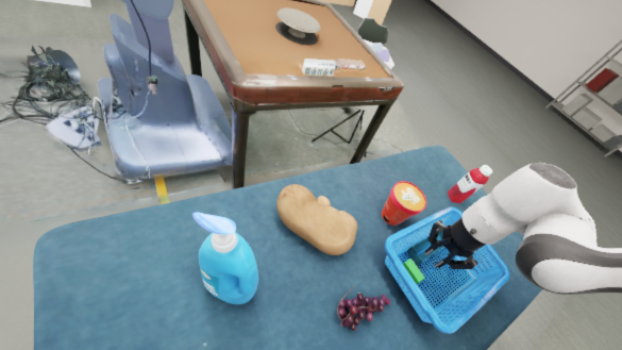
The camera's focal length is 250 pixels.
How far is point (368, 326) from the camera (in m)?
0.638
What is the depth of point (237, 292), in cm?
51.4
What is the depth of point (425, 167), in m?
1.100
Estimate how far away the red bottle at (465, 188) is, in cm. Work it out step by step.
Physical size ~ 15.8 cm
Endpoints: (451, 201), (482, 173)
Size in the image = sqrt((482 - 451)**2 + (201 - 173)**2) = 42 px
Depth = focal length * physical size / size in the image = 250 * 15.8 / 42 = 94.0 cm
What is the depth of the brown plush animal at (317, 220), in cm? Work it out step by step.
Physical size ~ 23.9 cm
Endpoints: (279, 194), (352, 244)
Size in the image = sqrt((352 - 279)**2 + (244 - 194)**2) = 88 px
Depth = focal length * physical size / size in the image = 250 * 23.9 / 88 = 67.9 cm
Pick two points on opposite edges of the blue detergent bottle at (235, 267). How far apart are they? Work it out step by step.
Physical size ~ 9.9 cm
Endpoints: (200, 269), (257, 267)
Size in the image = sqrt((257 - 200)**2 + (269 - 267)**2) = 57 px
